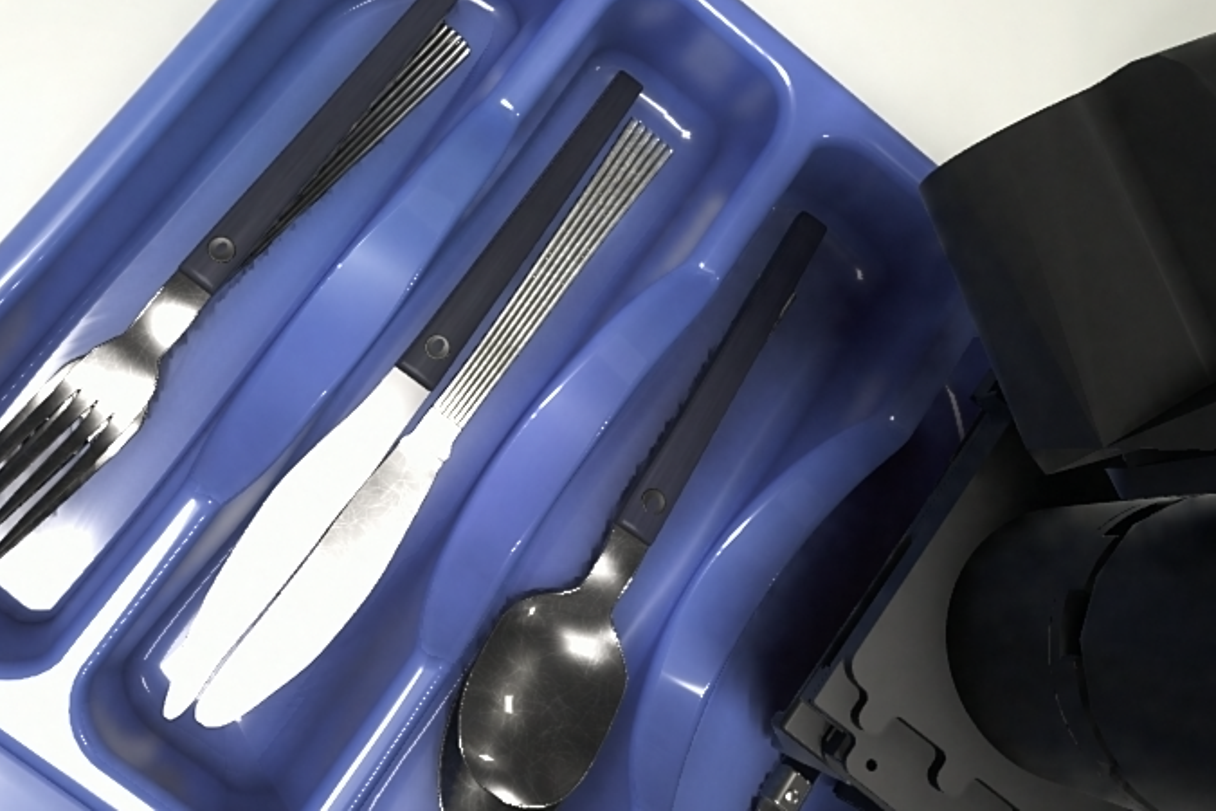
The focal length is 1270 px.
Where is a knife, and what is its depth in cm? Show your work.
Position in the image: (330, 469)
Opposite edges: (174, 670), (636, 81)
Apparent span = sqrt((636 - 174)^2 + (670 - 81)^2) = 749 px
Actual span ≈ 20.8 cm
Depth = focal length * actual span / apparent span = 1270 * 20.8 / 749 = 35.3 cm
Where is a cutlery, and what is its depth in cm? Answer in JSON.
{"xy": [539, 671], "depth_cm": 34.5}
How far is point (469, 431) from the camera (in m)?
0.36
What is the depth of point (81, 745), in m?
0.28
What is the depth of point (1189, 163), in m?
0.17
